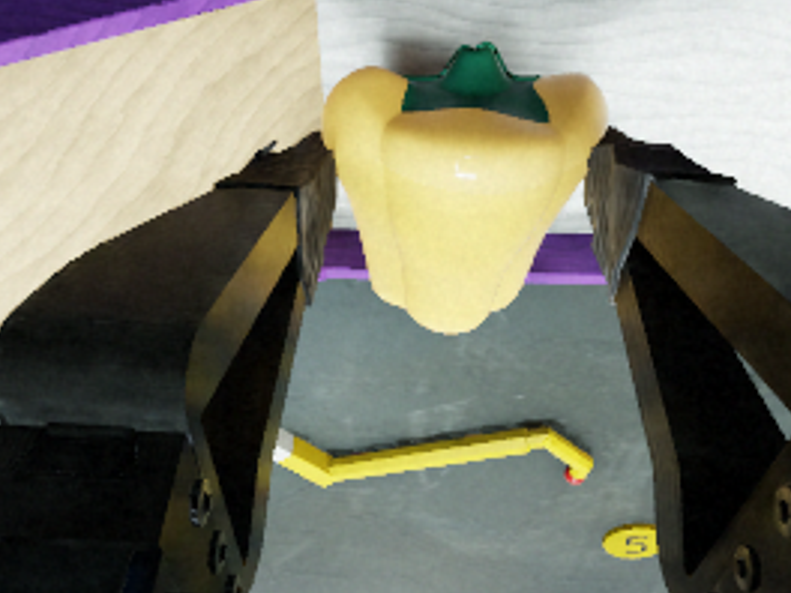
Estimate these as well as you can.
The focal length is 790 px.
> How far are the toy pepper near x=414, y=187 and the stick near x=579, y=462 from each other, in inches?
6.5 inches or so.
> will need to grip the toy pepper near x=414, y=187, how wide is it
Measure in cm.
Approximately 4.5 centimetres.
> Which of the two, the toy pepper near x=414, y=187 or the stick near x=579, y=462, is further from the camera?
Probably the stick.
